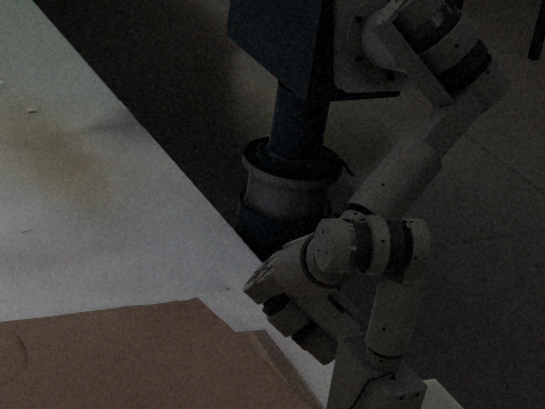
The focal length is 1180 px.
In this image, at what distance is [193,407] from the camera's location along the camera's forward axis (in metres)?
1.471

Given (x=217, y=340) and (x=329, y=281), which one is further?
(x=217, y=340)

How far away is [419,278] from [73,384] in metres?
0.596

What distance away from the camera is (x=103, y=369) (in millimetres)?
1512

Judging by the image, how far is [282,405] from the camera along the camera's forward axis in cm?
149.9

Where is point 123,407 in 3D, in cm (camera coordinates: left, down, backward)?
(18.4, 25.1, -145.0)

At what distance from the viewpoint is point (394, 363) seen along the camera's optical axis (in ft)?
3.557

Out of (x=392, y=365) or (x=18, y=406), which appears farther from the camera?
(x=18, y=406)

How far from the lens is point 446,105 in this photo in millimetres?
1453

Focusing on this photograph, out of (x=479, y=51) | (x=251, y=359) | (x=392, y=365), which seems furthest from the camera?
(x=251, y=359)

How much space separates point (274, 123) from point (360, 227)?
0.863 metres

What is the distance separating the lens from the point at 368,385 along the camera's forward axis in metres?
1.085

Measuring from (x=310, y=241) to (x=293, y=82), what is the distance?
62.8 cm

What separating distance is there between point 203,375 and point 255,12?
23.02 inches

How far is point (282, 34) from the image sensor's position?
68.38 inches

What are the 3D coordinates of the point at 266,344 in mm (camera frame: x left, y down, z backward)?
(8, 192, -1619)

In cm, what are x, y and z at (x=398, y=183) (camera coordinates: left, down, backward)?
(-14.2, -2.4, -134.7)

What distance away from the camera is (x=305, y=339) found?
1.285 metres

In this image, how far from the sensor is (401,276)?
41.06 inches

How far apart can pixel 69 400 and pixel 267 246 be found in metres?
0.543

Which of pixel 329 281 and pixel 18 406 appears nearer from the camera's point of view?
pixel 329 281

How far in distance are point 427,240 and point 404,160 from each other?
1.133 feet

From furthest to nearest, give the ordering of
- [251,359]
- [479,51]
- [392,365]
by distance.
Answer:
[251,359] > [479,51] > [392,365]
